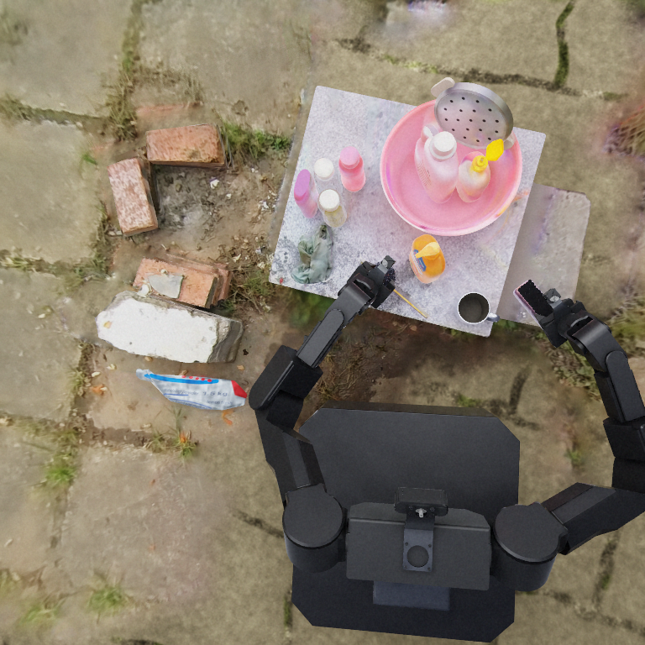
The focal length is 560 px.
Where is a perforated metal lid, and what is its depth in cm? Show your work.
Pixel: (473, 108)
Opposite edges: (434, 106), (513, 125)
Size in pixels = sqrt((513 - 434)^2 + (125 - 106)^2) = 81 px
Real size: about 19.0 cm
Distance = focal length * real size / size in pixels = 560 * 19.0 / 81 = 131.4 cm
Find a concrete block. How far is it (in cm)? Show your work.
Pixel: (211, 343)
Opposite edges: (100, 313), (229, 349)
Size in pixels = sqrt((229 - 100)^2 + (349 - 313)^2) = 134 px
Real size: about 40.3 cm
Distance = focal length * real size / size in pixels = 560 * 40.3 / 134 = 168.4 cm
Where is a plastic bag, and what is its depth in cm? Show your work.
Pixel: (227, 399)
Opposite edges: (155, 386), (246, 398)
Size in pixels = sqrt((246 - 155)^2 + (398 - 386)^2) = 92 px
Real size: about 27.6 cm
Distance = focal length * real size / size in pixels = 560 * 27.6 / 92 = 168.0 cm
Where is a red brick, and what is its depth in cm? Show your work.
Pixel: (139, 207)
Opposite edges: (124, 160), (140, 233)
Size in pixels = sqrt((140 - 124)^2 + (233 - 160)^2) = 75 px
Real size: about 24.1 cm
Distance = focal length * real size / size in pixels = 560 * 24.1 / 75 = 179.9 cm
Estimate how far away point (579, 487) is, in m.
1.144
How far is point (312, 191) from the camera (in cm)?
140.4
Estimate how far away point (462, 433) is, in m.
1.541
